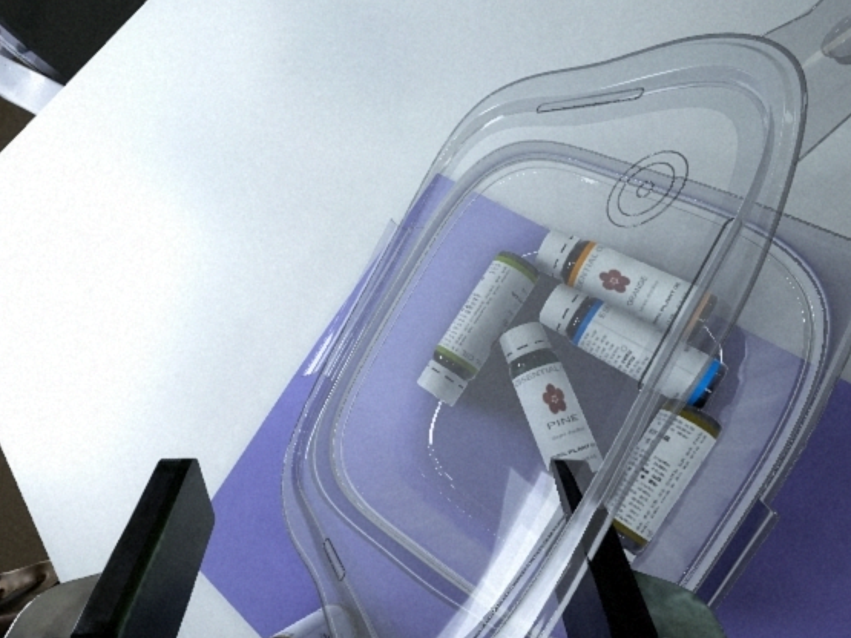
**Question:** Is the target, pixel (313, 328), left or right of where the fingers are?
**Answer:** left

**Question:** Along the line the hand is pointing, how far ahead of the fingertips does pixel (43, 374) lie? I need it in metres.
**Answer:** 0.203 m

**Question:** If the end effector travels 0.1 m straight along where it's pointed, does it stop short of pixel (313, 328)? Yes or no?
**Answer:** yes

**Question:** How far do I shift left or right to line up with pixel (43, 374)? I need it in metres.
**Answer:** left 0.239 m

